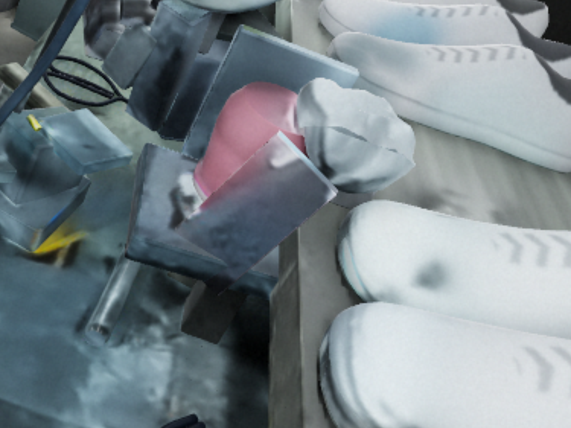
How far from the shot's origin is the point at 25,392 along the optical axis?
1.693 feet

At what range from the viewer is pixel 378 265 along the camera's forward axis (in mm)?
423

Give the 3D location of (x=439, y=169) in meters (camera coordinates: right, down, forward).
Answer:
(0.128, -0.038, 0.622)

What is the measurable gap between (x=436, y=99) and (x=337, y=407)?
384 mm

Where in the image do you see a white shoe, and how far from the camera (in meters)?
(471, 90), 0.665 meters

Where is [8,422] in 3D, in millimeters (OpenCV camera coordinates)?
(-191, 144, 493)

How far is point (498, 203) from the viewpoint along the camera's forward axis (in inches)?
24.58

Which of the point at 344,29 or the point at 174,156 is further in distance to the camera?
the point at 344,29

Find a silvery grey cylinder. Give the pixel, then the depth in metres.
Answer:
(101, 319), 0.570 metres

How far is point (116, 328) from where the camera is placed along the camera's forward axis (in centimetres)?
59.8

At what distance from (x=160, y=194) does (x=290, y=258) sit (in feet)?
0.31

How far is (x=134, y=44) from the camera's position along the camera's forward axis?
0.48m

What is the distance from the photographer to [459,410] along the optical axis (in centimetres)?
34.4

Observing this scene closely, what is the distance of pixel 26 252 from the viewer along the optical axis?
612 millimetres

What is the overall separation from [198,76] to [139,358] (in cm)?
23.6

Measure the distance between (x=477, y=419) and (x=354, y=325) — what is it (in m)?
0.07

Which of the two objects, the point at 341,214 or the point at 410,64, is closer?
the point at 341,214

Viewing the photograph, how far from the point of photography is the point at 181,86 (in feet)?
1.66

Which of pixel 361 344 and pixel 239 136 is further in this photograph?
pixel 239 136
